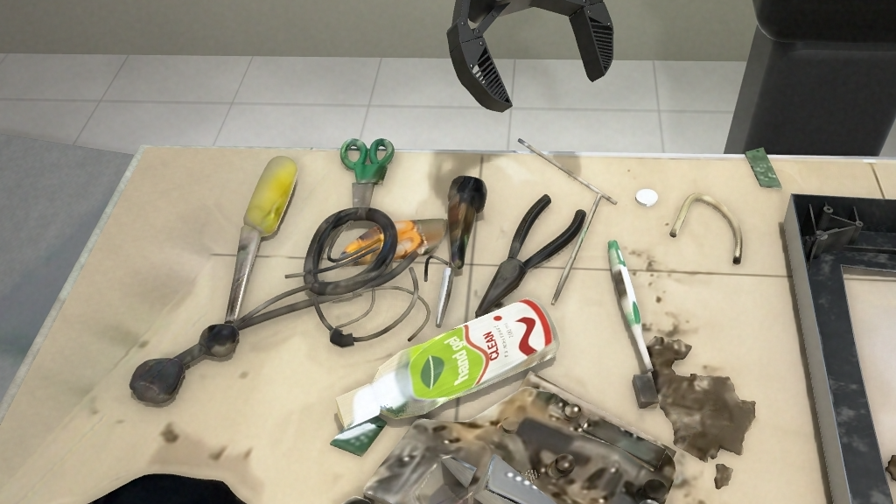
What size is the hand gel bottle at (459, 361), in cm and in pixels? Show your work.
Physical size ≈ 15.5 cm
Endpoints: (378, 397), (552, 322)
Size in the image = √((552 - 378)² + (397 - 322)²) = 189 px
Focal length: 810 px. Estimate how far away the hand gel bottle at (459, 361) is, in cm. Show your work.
Depth = focal length × physical size / size in the image = 810 × 15.5 / 189 = 66.4 cm
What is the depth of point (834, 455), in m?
0.585
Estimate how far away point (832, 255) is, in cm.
73.5
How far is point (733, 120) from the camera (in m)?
1.181
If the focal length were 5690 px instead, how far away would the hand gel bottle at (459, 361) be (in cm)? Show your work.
Depth = focal length × physical size / size in the image = 5690 × 15.5 / 189 = 466.6 cm
